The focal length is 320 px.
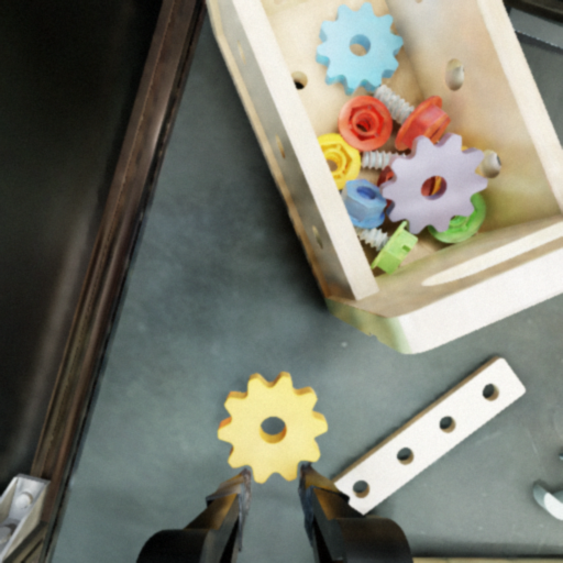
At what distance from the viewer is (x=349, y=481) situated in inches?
8.49

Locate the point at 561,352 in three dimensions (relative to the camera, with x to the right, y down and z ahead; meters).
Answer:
(0.199, 0.050, 0.227)

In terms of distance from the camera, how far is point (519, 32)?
0.735ft

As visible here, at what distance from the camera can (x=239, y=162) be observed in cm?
21.8

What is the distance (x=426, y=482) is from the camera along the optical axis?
0.734 feet

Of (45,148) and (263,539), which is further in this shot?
(263,539)

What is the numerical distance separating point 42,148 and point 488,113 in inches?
8.70

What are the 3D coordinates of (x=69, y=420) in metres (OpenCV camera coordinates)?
(-0.130, 0.086, 0.197)

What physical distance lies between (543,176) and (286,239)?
0.140m

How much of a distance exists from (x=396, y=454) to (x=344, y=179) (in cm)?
18.5

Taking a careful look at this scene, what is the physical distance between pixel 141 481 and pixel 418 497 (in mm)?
192

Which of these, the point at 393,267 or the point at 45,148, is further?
the point at 393,267

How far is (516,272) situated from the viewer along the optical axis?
92 millimetres

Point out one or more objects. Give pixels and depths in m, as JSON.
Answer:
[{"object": "light wooden flat strip", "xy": [426, 431], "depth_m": 0.217}, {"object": "blue gear", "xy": [381, 66], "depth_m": 0.199}, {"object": "purple gear", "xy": [453, 158], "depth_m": 0.167}, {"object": "red screw", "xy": [432, 125], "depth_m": 0.178}, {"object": "red nut", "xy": [377, 116], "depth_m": 0.197}, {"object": "yellow gear", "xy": [277, 449], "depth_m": 0.159}]

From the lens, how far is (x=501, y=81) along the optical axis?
0.153 meters

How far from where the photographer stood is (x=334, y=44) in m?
0.198

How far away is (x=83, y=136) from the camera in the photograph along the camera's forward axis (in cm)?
17.1

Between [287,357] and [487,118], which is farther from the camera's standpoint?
[287,357]
